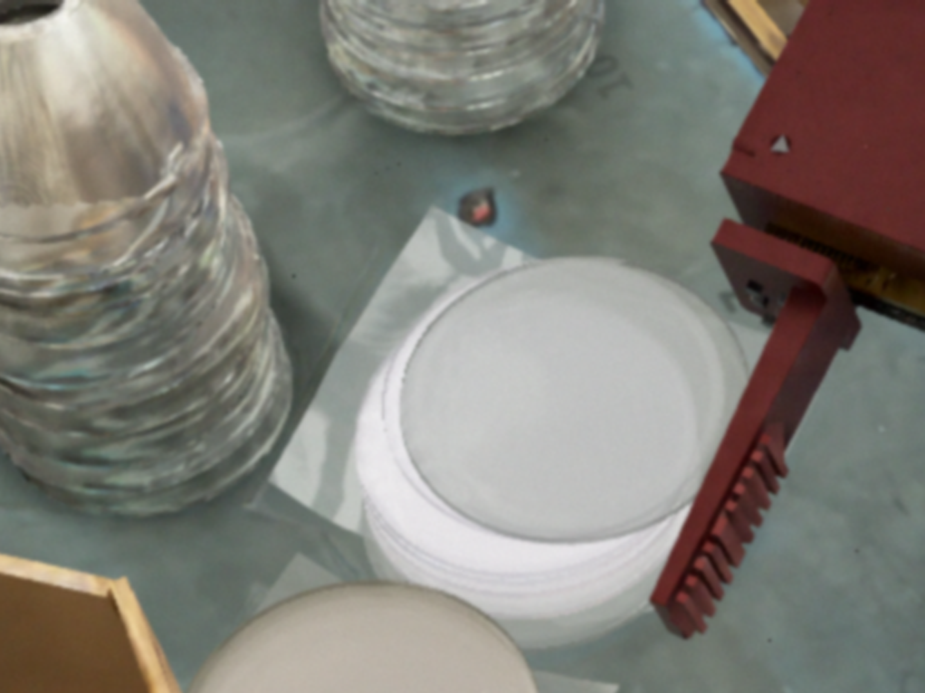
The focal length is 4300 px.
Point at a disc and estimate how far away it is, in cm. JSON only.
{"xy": [597, 593], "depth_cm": 104.5}
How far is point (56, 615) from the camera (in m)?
0.86
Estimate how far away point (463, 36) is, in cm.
111.6
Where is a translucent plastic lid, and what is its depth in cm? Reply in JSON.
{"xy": [530, 430], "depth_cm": 105.5}
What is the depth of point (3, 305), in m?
1.02
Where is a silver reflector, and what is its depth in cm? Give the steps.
Pixel: (32, 110)
Opposite edges: (49, 16), (49, 243)
Size in pixels = 243 - 16 = 227 px
True size ~ 5.5 cm
Distance = focal length * true size / size in pixels = 4300 * 5.5 / 227 = 104.2 cm
